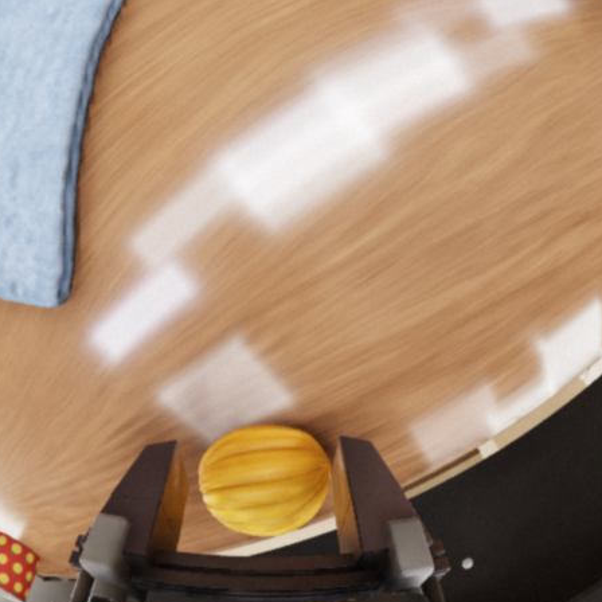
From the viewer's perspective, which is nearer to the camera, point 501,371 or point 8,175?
point 8,175

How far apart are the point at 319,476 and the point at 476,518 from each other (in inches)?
4.03

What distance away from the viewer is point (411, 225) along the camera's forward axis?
0.09m

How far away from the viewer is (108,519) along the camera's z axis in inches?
2.23

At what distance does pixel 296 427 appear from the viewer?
114 mm

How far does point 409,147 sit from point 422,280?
0.126 feet

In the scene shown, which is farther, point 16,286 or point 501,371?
point 501,371

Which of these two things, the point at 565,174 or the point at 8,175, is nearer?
the point at 8,175

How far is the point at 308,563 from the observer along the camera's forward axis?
0.06 metres

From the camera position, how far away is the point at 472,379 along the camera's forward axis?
111mm

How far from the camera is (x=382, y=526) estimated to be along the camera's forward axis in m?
0.07

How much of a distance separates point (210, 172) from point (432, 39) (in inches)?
2.84

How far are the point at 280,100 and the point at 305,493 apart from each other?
0.402 ft

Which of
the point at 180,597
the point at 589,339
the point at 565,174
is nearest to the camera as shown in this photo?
the point at 565,174

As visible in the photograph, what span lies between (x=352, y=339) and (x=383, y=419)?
38mm

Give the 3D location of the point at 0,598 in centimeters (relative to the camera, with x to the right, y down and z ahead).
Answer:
(-59.5, 57.5, 25.2)

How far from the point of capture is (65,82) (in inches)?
2.17

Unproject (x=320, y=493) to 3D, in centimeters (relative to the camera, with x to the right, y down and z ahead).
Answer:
(0.9, 7.2, 10.9)

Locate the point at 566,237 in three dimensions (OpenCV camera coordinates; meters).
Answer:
(0.095, -0.026, 0.091)

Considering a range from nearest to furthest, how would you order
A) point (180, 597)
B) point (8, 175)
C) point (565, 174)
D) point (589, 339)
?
point (8, 175), point (565, 174), point (589, 339), point (180, 597)

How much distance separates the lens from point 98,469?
0.393 feet

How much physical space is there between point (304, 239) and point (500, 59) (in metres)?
0.08

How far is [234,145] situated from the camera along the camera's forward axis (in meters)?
0.08
